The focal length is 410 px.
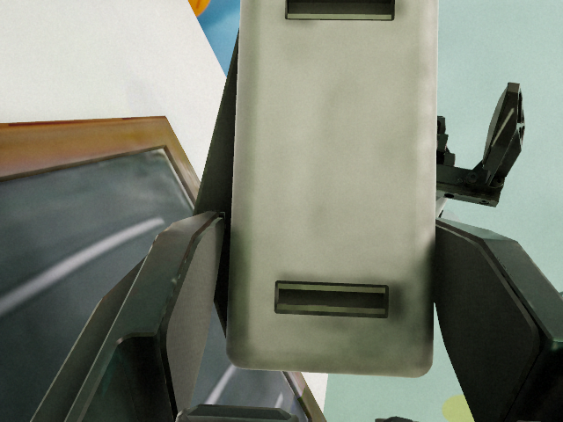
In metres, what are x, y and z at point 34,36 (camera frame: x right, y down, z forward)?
(-0.140, -0.099, 0.232)

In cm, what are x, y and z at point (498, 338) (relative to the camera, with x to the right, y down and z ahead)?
(3.7, 2.2, 7.0)

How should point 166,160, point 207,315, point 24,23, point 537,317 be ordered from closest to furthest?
point 537,317 → point 207,315 → point 24,23 → point 166,160

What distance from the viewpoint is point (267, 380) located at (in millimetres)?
306

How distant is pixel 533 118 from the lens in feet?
1.639

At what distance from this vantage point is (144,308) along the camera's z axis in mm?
64

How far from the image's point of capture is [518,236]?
1.745 feet

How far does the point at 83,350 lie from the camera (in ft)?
0.211

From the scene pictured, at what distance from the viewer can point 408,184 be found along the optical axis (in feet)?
0.309

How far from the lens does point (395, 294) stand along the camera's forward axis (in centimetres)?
9.3

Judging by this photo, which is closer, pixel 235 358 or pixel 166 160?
pixel 235 358

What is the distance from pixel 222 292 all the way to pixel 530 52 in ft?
1.766

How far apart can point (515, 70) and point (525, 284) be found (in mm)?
529

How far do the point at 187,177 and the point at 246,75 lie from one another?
227mm

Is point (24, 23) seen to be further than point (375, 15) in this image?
Yes

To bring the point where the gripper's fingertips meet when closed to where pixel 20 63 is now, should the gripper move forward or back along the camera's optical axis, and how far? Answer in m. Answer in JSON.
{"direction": "forward", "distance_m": 0.101}

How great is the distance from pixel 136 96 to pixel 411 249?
0.274 meters

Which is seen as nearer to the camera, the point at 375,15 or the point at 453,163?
the point at 375,15

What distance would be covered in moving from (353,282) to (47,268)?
140mm

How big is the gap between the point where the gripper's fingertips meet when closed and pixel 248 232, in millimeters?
26

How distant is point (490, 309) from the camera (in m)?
0.073

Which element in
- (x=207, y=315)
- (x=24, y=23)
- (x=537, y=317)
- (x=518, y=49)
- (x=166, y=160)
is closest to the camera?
(x=537, y=317)

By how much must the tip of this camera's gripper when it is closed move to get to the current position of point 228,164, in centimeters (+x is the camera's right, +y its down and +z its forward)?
(-2.8, -1.6, 0.5)

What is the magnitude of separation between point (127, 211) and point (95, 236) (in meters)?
0.035

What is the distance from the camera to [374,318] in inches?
3.66

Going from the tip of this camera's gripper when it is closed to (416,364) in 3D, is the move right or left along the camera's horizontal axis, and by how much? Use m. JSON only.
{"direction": "right", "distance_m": 0.018}

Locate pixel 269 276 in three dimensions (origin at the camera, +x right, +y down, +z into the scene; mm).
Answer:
(-3, 15, 95)
